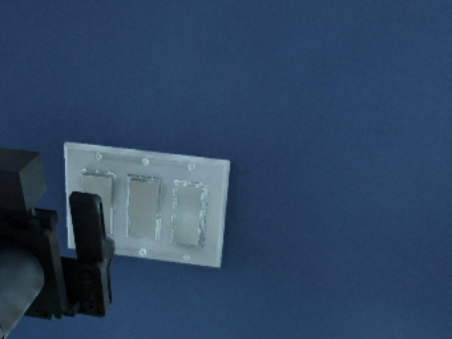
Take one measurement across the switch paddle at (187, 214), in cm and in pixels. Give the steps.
Actual size: about 6.0 cm
Endpoints: (185, 243), (190, 185)
Apparent size = sqrt((190 - 185)^2 + (243 - 185)^2) = 58 px
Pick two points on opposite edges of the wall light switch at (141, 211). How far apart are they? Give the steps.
Actual size: about 11.1 cm
Endpoints: (136, 256), (148, 151)
Apparent size = sqrt((148 - 136)^2 + (256 - 151)^2) = 106 px
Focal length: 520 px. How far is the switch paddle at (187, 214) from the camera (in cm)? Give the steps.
Distance = focal length * actual size / apparent size = 520 * 6.0 / 58 = 53.8 cm
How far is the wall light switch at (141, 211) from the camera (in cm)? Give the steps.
Distance = focal length * actual size / apparent size = 520 * 11.1 / 106 = 54.5 cm
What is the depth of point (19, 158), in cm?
29.2
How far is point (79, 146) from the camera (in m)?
0.504
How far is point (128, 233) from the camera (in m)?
0.533
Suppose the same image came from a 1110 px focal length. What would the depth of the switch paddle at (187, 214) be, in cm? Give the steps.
Distance = focal length * actual size / apparent size = 1110 * 6.0 / 58 = 114.8 cm
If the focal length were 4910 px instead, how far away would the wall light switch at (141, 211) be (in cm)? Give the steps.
Distance = focal length * actual size / apparent size = 4910 * 11.1 / 106 = 514.2 cm
